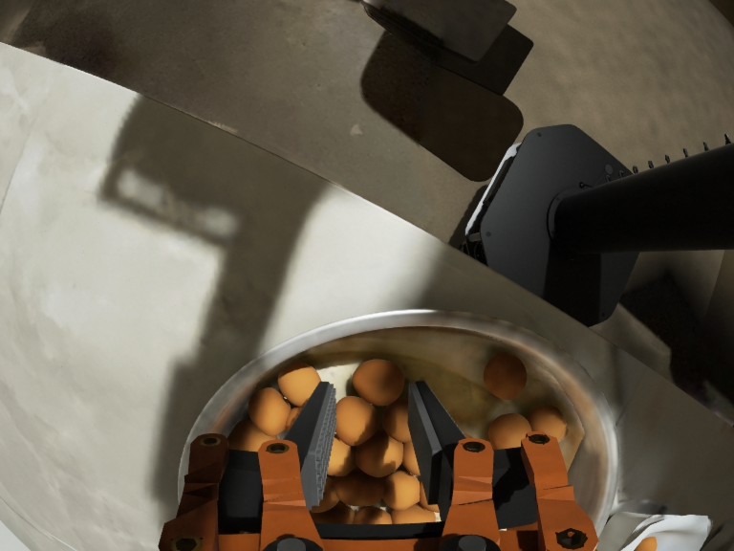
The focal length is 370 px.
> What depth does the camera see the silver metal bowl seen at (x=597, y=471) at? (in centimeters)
18.0
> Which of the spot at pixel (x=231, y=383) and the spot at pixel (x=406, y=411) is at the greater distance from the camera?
spot at pixel (x=406, y=411)
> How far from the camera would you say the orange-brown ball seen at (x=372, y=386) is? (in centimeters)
19.2
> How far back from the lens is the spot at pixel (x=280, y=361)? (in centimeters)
16.6
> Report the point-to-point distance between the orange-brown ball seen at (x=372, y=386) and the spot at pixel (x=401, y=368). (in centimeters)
3.1
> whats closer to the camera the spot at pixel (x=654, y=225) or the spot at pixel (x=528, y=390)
spot at pixel (x=528, y=390)
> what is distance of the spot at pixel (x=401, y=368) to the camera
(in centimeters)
21.7
